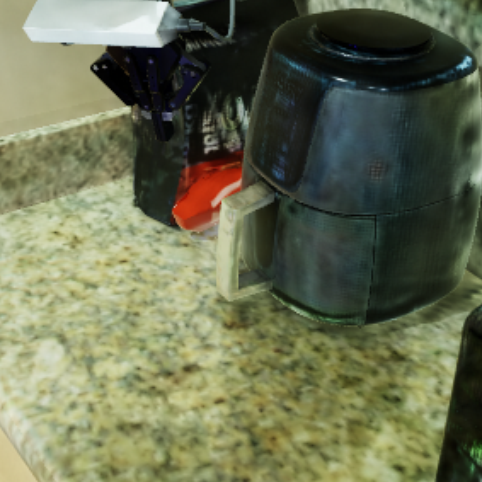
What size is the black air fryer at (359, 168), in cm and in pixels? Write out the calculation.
Real size ≈ 37.5 cm
Edges: (323, 323), (395, 14)
Size in the image = √((395 − 323)² + (323 − 14)²) = 317 px
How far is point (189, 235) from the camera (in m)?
1.259
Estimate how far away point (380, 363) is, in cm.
105.9
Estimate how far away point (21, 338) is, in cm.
104.7
